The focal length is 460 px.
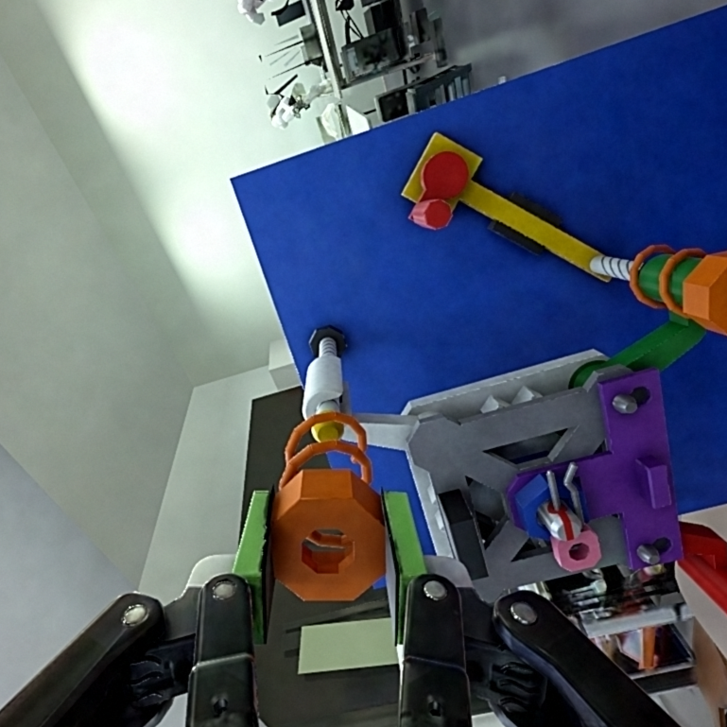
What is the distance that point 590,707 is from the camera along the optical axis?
9.0 centimetres

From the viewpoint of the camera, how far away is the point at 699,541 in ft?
1.028

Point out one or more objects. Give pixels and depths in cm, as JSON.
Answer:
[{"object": "orange coil spring ring", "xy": [337, 577], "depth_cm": 14.5}, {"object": "nut", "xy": [536, 529], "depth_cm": 27.5}, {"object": "lock plate", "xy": [643, 483], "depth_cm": 27.9}, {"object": "bolt", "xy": [567, 528], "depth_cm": 25.9}]

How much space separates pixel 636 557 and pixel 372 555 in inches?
9.11

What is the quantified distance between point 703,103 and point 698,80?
1.5cm

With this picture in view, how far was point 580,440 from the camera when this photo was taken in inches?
10.91

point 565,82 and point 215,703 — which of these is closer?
point 215,703

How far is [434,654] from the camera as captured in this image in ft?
0.315

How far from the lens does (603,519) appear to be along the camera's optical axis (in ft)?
0.971

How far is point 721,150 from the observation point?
0.330 metres

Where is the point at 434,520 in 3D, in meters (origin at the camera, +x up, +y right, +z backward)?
(-0.101, 0.044, -0.313)

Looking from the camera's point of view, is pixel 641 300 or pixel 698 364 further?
pixel 698 364

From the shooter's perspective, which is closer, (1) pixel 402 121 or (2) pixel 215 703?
(2) pixel 215 703

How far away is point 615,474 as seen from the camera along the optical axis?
281mm

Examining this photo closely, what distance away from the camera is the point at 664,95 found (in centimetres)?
31.5

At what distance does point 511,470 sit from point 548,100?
240 millimetres

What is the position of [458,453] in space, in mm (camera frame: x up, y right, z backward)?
(-50, 52, -274)

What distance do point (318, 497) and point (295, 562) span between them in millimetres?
23
